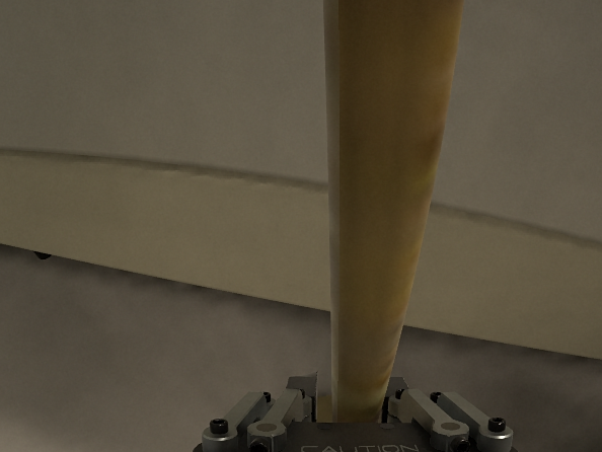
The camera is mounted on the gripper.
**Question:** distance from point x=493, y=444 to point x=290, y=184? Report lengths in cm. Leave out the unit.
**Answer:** 28.4

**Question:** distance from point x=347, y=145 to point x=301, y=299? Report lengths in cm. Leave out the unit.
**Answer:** 41.8

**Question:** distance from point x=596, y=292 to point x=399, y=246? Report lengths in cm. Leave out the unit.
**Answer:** 38.7

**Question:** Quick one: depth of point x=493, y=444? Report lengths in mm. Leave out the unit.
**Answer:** 103

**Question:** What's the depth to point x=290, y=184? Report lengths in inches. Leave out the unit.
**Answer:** 14.4

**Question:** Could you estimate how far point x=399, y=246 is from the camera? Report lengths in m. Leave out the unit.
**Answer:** 0.082

